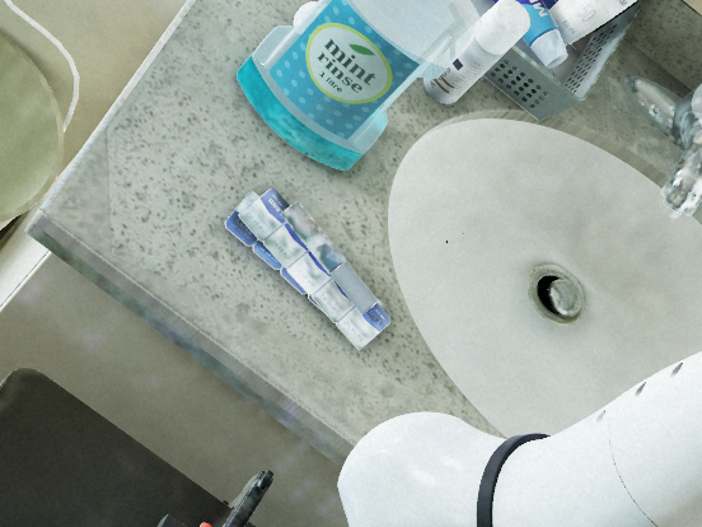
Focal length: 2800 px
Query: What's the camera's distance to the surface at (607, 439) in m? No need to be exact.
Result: 1.7 meters
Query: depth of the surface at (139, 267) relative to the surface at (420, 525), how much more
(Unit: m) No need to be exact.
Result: 0.4 meters
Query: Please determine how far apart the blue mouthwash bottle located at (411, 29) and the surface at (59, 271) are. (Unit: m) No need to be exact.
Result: 0.3 meters
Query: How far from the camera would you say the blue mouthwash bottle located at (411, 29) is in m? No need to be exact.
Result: 2.1 meters
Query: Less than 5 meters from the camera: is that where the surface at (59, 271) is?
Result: Yes
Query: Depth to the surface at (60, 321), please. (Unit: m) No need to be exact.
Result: 2.3 meters
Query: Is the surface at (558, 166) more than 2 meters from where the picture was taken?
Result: Yes
